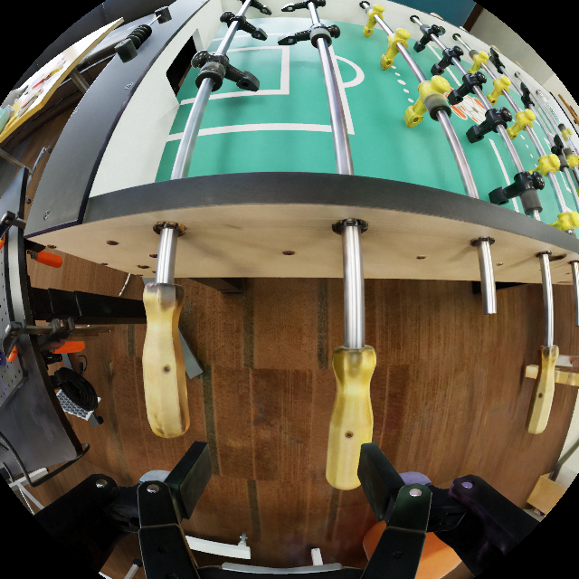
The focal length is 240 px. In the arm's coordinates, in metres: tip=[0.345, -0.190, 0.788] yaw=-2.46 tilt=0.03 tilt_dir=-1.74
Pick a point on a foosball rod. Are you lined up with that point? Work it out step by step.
Foosball rod: pixel (173, 381)
Going straight down, the gripper lands at: (284, 333)
Offset right in the image ≈ -0.084 m
Offset up in the image ≈ 0.022 m (measured parallel to the ground, though from here the point appears below the landing spot)
Image right, in the arm's axes = (cos(yaw), sin(yaw)) = (cos(-2.46), sin(-2.46)) = (-0.777, -0.630)
Image up, in the arm's axes = (-sin(yaw), cos(yaw)) = (0.630, -0.777)
Move = offset right × image right + offset up × image up = -0.084 × (-0.777, -0.630) + 0.022 × (0.630, -0.777) = (0.079, 0.036) m
Goal = tip + move = (0.345, -0.190) + (0.079, 0.036) = (0.424, -0.154) m
Length of the move = √(0.079² + 0.036²) = 0.087 m
Lined up (within 0.02 m)? 0.087 ≥ 0.02, so no
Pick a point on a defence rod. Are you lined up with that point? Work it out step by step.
Defence rod: pixel (351, 388)
Going straight down, the gripper lands at: (284, 333)
Offset right in the image ≈ 0.047 m
Offset up in the image ≈ 0.020 m (measured parallel to the ground, though from here the point appears below the landing spot)
Image right, in the arm's axes = (cos(yaw), sin(yaw)) = (cos(-2.46), sin(-2.46)) = (-0.777, -0.630)
Image up, in the arm's axes = (-sin(yaw), cos(yaw)) = (0.630, -0.777)
Move = offset right × image right + offset up × image up = 0.047 × (-0.777, -0.630) + 0.020 × (0.630, -0.777) = (-0.024, -0.045) m
Goal = tip + move = (0.345, -0.190) + (-0.024, -0.045) = (0.321, -0.235) m
Length of the move = √((-0.024)² + (-0.045)²) = 0.051 m
Lined up (within 0.02 m)? 0.051 ≥ 0.02, so no
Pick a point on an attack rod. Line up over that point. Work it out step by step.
Attack rod: pixel (441, 114)
Going straight down, the gripper lands at: (284, 333)
Offset right in the image ≈ 0.197 m
Offset up in the image ≈ 0.316 m
Image right, in the arm's axes = (cos(yaw), sin(yaw)) = (cos(-2.46), sin(-2.46)) = (-0.777, -0.630)
Image up, in the arm's axes = (-sin(yaw), cos(yaw)) = (0.630, -0.777)
Move = offset right × image right + offset up × image up = 0.197 × (-0.777, -0.630) + 0.316 × (0.630, -0.777) = (0.046, -0.370) m
Goal = tip + move = (0.345, -0.190) + (0.046, -0.370) = (0.391, -0.560) m
Length of the move = √(0.046² + (-0.370)²) = 0.373 m
Lined up to begin with (within 0.02 m)? 0.373 ≥ 0.02, so no
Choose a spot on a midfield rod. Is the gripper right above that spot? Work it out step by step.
Midfield rod: pixel (530, 202)
Going straight down, the gripper lands at: (284, 333)
Offset right in the image ≈ 0.337 m
Offset up in the image ≈ 0.214 m
Image right, in the arm's axes = (cos(yaw), sin(yaw)) = (cos(-2.46), sin(-2.46)) = (-0.777, -0.630)
Image up, in the arm's axes = (-sin(yaw), cos(yaw)) = (0.630, -0.777)
Move = offset right × image right + offset up × image up = 0.337 × (-0.777, -0.630) + 0.214 × (0.630, -0.777) = (-0.127, -0.379) m
Goal = tip + move = (0.345, -0.190) + (-0.127, -0.379) = (0.218, -0.569) m
Length of the move = √((-0.127)² + (-0.379)²) = 0.400 m
Lined up (within 0.02 m)? 0.400 ≥ 0.02, so no
